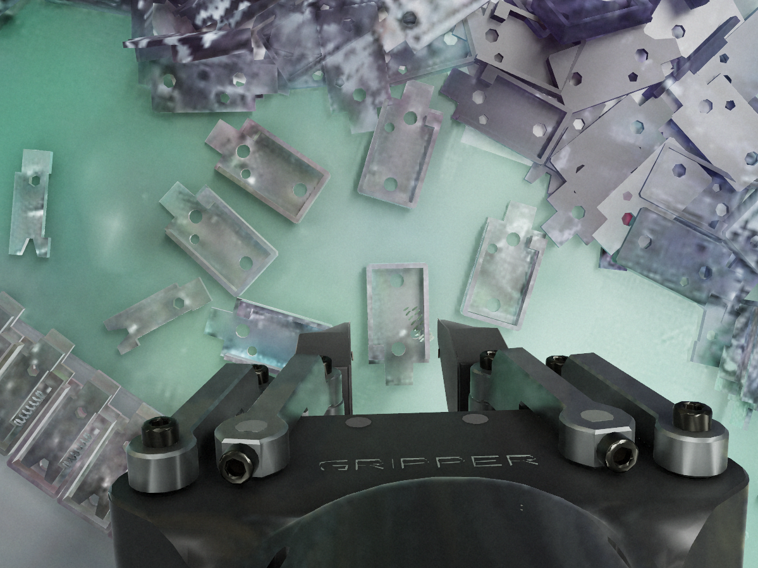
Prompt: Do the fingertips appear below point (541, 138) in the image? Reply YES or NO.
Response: YES

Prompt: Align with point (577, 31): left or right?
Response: right

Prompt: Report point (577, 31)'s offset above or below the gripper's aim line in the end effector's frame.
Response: 8.4 centimetres up

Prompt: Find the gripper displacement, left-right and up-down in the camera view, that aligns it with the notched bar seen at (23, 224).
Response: 11.1 centimetres to the left / 2.8 centimetres up

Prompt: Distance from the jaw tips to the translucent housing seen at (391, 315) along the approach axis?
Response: 1.7 centimetres

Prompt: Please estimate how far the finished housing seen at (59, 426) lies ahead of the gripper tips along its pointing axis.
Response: 0.5 centimetres

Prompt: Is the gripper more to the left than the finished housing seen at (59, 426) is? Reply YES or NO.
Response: NO

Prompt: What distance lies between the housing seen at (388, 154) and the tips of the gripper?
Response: 5.5 centimetres

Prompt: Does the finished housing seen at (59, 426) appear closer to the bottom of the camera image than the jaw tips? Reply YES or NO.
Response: YES

